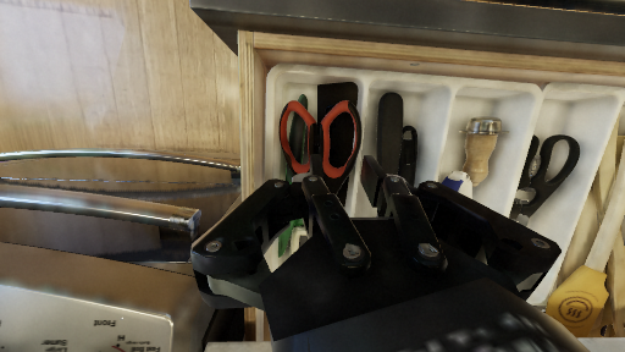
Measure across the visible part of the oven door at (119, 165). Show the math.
Actual span ≈ 7.6 cm
Edge pixels: (119, 180), (120, 149)
Span in the image = √((120 − 119)² + (180 − 149)²) = 31 px
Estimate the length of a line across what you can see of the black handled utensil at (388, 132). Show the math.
Actual span ≈ 3.1 cm
Edge pixels: (375, 132), (402, 133)
Span in the image = √((402 − 375)² + (133 − 132)²) = 27 px
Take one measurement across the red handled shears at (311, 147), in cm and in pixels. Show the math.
Actual span ≈ 8.8 cm
Edge pixels: (282, 147), (360, 147)
Span in the image = 360 − 282 = 78 px
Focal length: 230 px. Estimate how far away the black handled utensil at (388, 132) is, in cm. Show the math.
Depth = focal length × actual span ÷ span in the image = 230 × 3.1 ÷ 27 = 26.4 cm
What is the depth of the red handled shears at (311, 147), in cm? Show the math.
Depth = focal length × actual span ÷ span in the image = 230 × 8.8 ÷ 78 = 25.9 cm
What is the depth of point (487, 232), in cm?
9.3
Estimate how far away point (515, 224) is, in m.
0.096
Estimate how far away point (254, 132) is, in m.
0.195
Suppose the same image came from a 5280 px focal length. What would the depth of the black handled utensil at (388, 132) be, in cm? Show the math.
Depth = focal length × actual span ÷ span in the image = 5280 × 3.1 ÷ 27 = 606.2 cm
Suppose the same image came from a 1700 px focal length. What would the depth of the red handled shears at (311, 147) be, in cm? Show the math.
Depth = focal length × actual span ÷ span in the image = 1700 × 8.8 ÷ 78 = 191.8 cm
